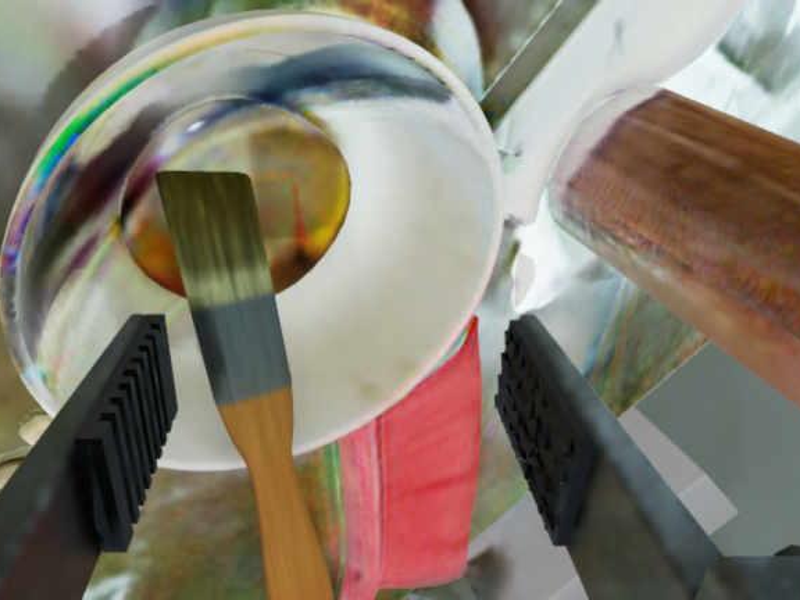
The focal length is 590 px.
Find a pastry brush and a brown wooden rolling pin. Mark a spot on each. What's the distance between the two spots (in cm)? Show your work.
Pastry brush: pixel (238, 286), depth ≈ 20.3 cm
Brown wooden rolling pin: pixel (756, 210), depth ≈ 21.2 cm
Offset in the image plane ≈ 18.6 cm
Depth offset = 21.2 − 20.3 = 0.9 cm
Straight-line distance = √(offset in the image plane² + depth offset²) = √(18.6² + 0.9²) = 18.6 cm
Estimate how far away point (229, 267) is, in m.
0.202
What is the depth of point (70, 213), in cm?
18.6
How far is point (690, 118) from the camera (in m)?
0.249
